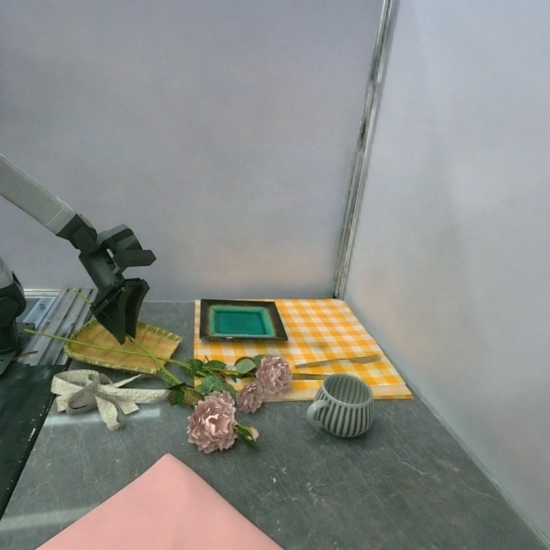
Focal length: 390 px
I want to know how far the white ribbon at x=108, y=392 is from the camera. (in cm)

68.2

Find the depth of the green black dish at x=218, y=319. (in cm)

99.5

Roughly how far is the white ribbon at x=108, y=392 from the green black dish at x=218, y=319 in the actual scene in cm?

35.8

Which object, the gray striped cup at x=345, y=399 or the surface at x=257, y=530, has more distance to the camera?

gray striped cup at x=345, y=399

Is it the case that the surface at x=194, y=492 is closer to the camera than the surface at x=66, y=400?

yes

